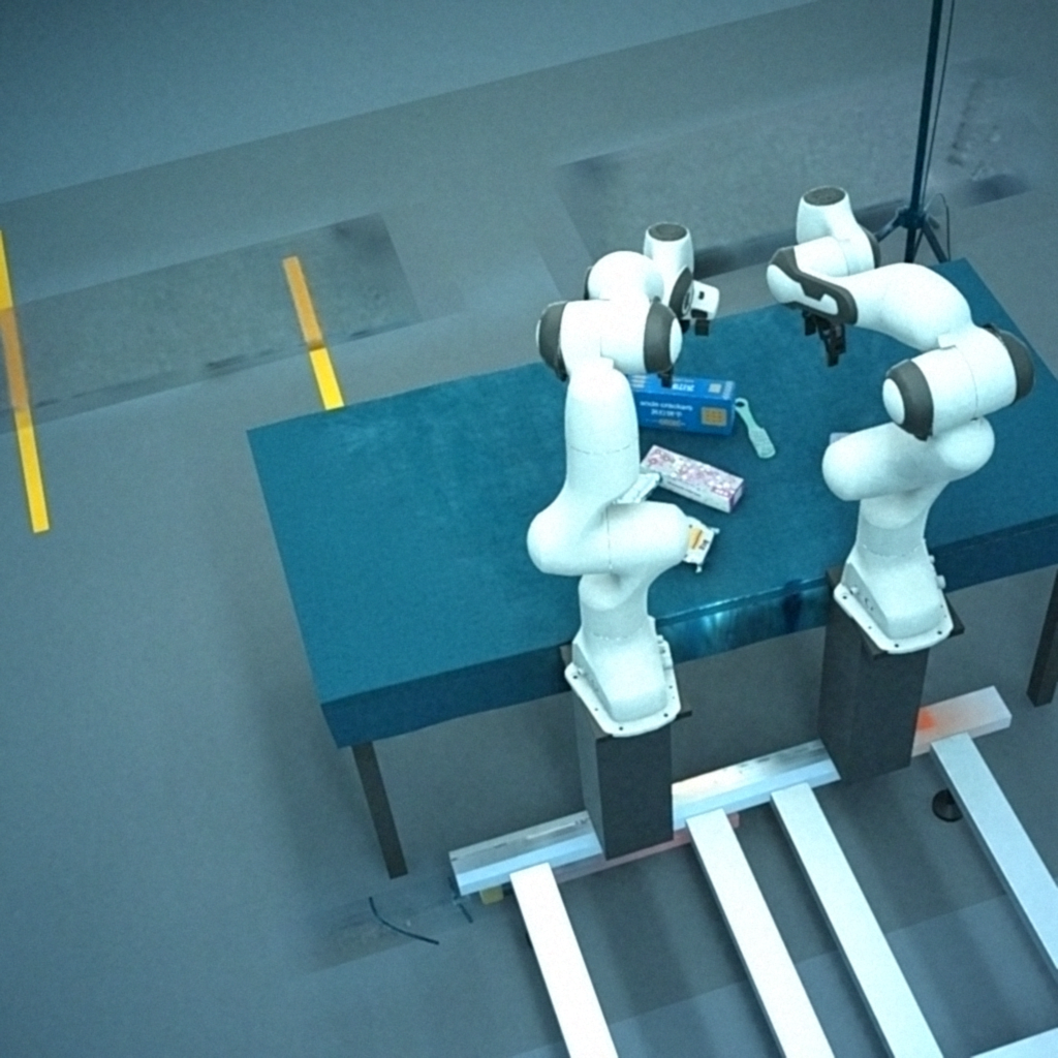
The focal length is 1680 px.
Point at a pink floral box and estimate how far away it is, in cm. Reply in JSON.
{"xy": [715, 493], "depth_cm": 310.4}
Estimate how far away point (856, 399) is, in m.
3.287
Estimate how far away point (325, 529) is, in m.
3.179
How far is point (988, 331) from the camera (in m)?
2.399
